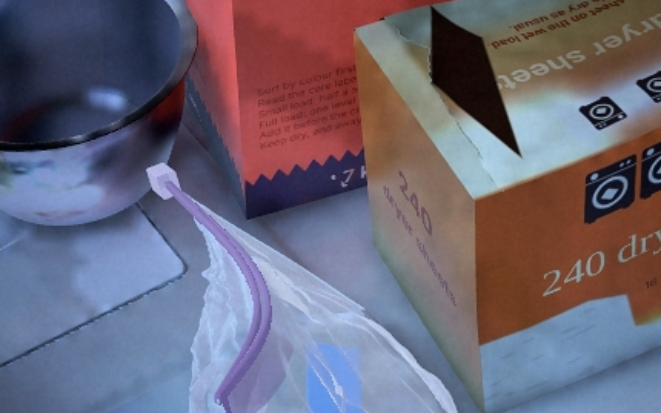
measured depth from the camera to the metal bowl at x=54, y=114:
0.754 meters
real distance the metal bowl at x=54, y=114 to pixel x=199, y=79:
0.082 meters
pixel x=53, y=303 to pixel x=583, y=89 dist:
0.247 meters
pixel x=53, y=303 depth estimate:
0.674 meters
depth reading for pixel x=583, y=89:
0.569 meters
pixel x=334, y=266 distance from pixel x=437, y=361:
0.068 meters
